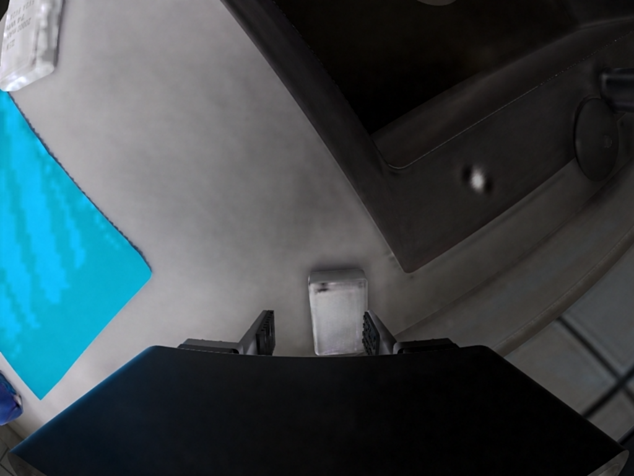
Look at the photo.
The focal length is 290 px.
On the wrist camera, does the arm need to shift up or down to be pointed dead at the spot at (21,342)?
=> down
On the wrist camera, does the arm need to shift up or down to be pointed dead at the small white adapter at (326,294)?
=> up
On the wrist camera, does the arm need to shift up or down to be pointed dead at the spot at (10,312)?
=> down
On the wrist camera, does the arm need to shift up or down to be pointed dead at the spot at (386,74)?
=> up
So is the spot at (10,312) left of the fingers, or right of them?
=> left
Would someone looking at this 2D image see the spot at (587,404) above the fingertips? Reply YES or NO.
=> NO
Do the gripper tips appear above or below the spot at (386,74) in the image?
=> below
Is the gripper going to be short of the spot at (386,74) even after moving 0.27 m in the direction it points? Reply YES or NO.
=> NO
